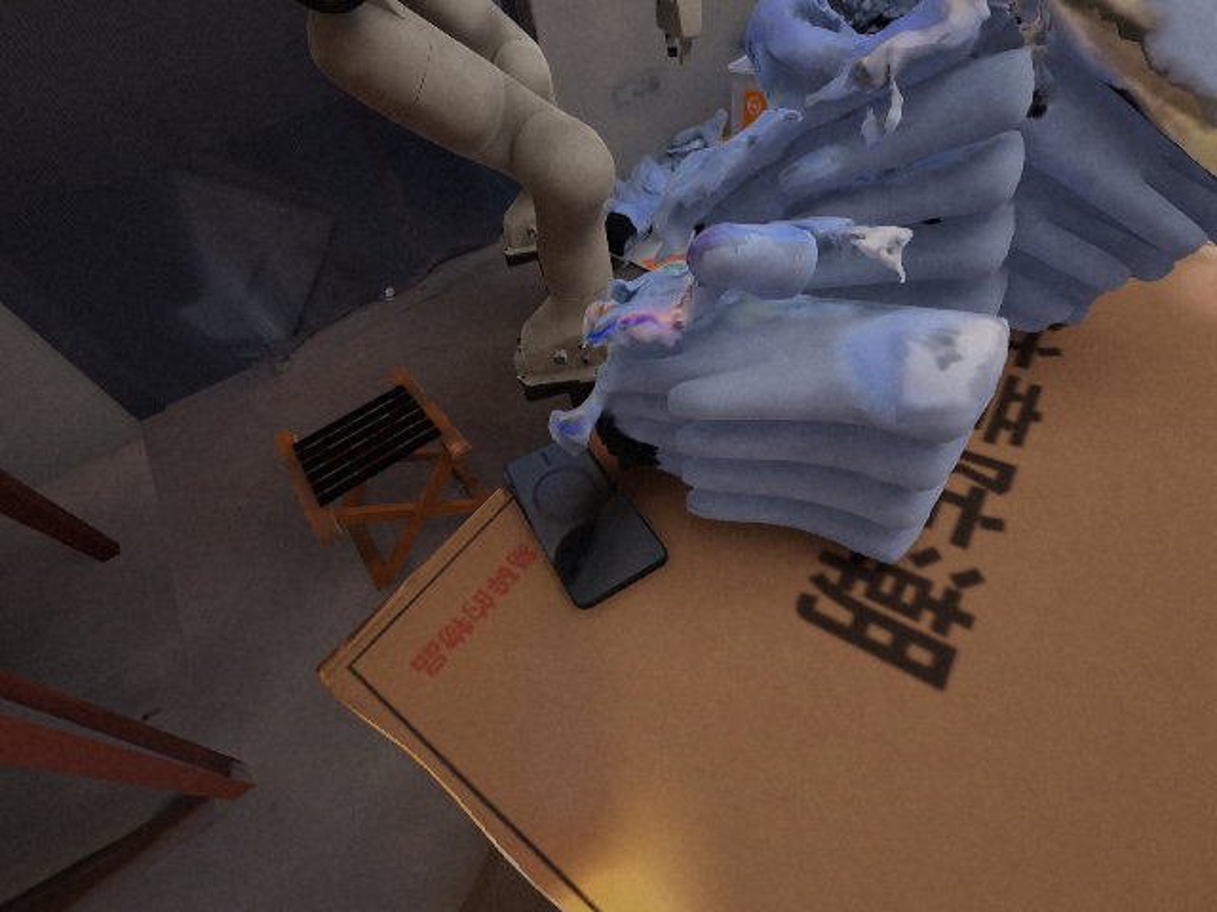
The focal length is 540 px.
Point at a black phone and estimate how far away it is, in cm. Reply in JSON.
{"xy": [550, 494], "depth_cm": 42.4}
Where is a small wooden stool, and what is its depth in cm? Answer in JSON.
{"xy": [375, 453], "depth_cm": 88.5}
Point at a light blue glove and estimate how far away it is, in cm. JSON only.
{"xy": [710, 130], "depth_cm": 177.9}
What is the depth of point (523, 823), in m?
0.28
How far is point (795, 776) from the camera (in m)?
0.28
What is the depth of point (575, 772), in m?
0.29
